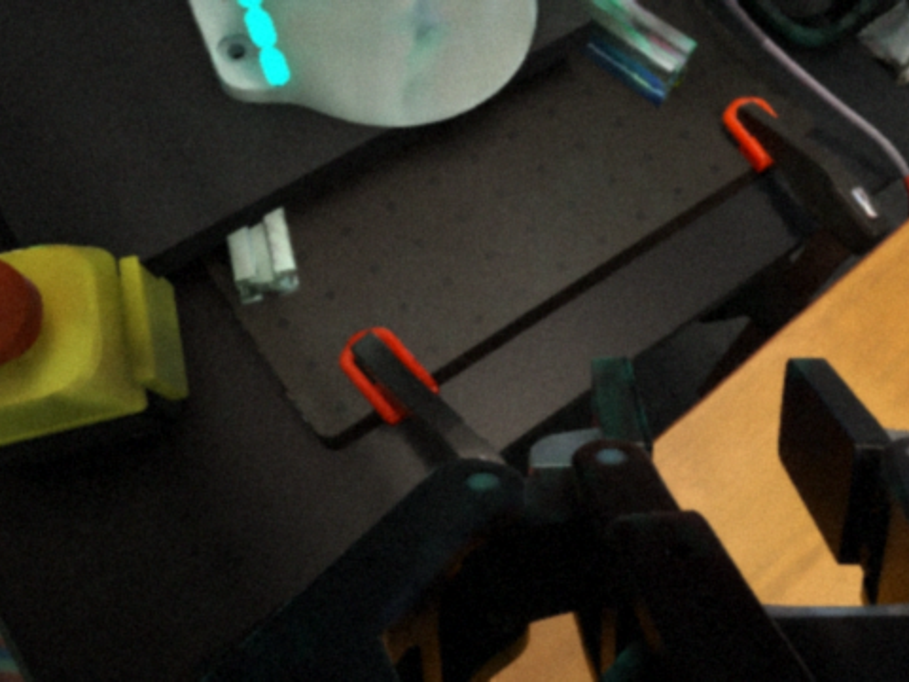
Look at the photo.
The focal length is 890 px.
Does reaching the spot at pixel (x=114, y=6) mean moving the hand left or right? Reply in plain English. With the gripper as reference, the spot at pixel (x=114, y=6) sits to the left.
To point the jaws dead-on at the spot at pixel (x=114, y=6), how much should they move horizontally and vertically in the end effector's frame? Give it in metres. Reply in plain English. To line the gripper up with the spot at pixel (x=114, y=6) in its own frame, it should move 0.236 m to the left and 0.068 m up.
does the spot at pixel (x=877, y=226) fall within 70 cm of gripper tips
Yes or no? Yes.
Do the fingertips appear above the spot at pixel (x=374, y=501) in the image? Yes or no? Yes.
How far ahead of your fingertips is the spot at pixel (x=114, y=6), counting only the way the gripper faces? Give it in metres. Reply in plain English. The forward distance from the fingertips along the gripper's axis to the spot at pixel (x=114, y=6) is 0.308 m.
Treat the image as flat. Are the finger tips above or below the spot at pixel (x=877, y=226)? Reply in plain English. In the image, the finger tips are below the spot at pixel (x=877, y=226).
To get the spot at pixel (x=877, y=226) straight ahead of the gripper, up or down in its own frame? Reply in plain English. In the gripper frame, the vertical direction toward the spot at pixel (x=877, y=226) is down.
